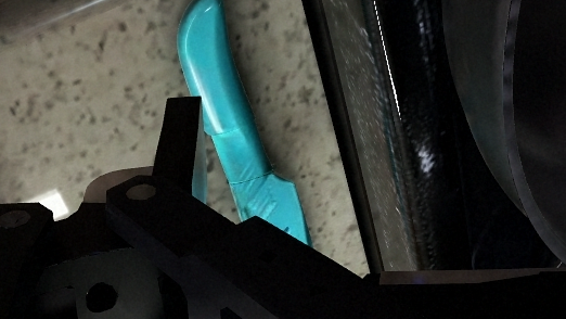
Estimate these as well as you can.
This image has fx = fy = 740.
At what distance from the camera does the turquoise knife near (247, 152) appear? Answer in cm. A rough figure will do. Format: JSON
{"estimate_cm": 32}

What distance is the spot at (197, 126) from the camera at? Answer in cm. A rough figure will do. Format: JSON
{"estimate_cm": 14}

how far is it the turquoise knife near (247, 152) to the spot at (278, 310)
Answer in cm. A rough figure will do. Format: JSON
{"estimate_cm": 24}

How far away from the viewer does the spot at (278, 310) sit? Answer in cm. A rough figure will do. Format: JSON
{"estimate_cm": 8}

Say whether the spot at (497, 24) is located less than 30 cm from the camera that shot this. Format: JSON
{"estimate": true}

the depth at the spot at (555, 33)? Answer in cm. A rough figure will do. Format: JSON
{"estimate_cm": 29}

